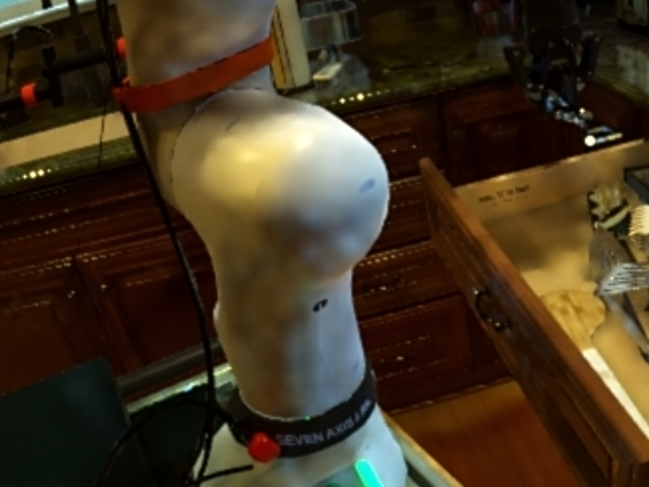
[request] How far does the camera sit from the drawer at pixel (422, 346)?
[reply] 1570 mm
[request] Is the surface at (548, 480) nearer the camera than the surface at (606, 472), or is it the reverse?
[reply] the surface at (606, 472)
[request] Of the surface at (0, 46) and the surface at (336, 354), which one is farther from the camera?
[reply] the surface at (0, 46)
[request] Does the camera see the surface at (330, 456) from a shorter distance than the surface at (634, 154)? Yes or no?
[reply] yes
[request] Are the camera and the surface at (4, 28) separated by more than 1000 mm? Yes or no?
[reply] yes
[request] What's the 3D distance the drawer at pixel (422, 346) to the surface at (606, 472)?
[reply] 1059 mm
